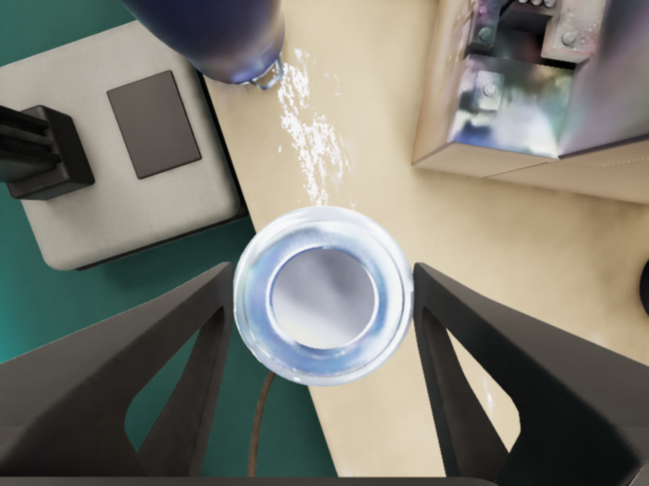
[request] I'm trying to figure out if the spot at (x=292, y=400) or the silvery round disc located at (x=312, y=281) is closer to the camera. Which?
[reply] The silvery round disc located at (x=312, y=281).
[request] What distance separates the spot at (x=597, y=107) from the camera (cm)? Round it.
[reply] Around 14 cm.
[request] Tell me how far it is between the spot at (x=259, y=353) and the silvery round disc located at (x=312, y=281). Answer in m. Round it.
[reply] Around 0.03 m.
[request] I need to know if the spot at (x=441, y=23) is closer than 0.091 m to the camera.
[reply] Nope.
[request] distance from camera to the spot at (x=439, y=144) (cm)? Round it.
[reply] Around 18 cm.
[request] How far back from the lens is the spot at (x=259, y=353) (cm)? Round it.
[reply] Around 11 cm.
